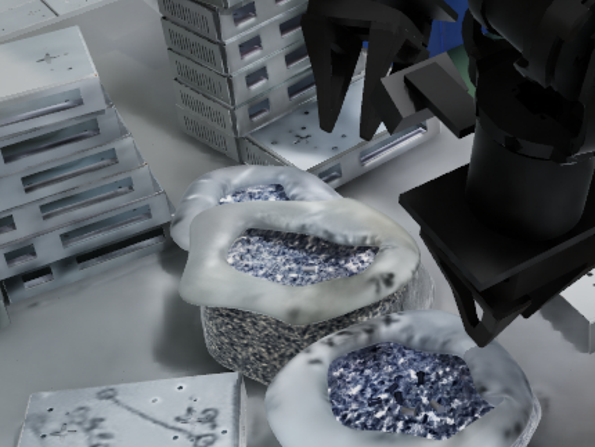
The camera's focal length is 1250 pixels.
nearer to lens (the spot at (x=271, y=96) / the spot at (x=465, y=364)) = the spot at (x=465, y=364)
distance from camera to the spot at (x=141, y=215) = 92.6cm
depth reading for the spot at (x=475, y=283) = 57.2cm
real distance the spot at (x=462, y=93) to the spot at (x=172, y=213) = 35.7cm
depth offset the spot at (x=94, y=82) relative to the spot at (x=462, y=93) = 20.9cm
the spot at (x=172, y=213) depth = 93.6cm
